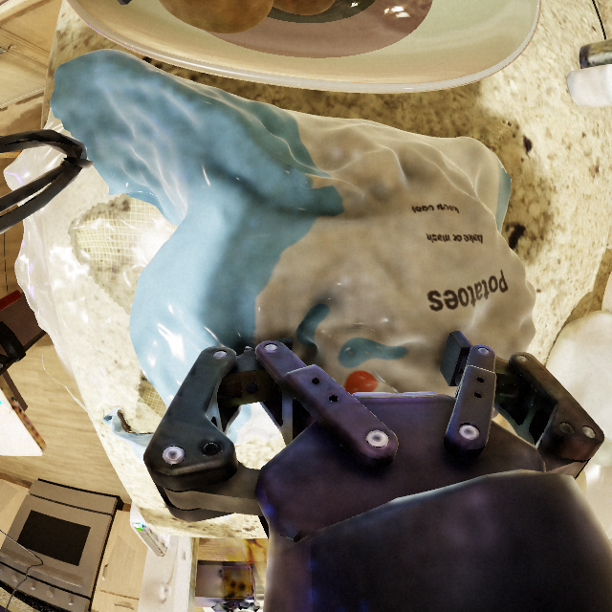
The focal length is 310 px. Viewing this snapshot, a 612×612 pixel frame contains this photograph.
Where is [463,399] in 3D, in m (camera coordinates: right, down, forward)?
(0.047, 0.028, 0.082)

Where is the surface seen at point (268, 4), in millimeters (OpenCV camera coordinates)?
(-21, -169, 115)

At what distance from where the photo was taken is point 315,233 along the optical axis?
4.87 inches

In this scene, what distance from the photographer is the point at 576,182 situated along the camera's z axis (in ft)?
0.780

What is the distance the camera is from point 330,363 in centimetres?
12.5

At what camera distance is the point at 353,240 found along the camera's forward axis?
12.8cm

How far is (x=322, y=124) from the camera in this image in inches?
5.99

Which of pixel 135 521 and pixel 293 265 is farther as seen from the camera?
pixel 135 521

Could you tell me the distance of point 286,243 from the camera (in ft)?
0.405

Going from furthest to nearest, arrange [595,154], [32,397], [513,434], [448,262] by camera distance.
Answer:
[32,397], [595,154], [448,262], [513,434]

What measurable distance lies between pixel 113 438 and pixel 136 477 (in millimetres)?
70

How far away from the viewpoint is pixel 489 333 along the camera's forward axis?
150mm

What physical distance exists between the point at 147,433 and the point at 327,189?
0.197 m

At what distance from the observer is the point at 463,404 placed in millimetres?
79

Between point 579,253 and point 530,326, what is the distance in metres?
0.235

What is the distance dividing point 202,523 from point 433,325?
42.5cm

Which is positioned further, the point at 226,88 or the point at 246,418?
the point at 226,88

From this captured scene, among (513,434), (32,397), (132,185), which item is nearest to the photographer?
(513,434)

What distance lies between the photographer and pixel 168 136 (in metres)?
0.120

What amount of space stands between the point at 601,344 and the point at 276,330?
0.355m

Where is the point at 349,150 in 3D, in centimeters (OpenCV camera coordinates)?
(2.1, -7.5, 13.6)

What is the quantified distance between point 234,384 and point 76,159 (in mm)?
100

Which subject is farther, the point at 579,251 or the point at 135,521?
the point at 135,521
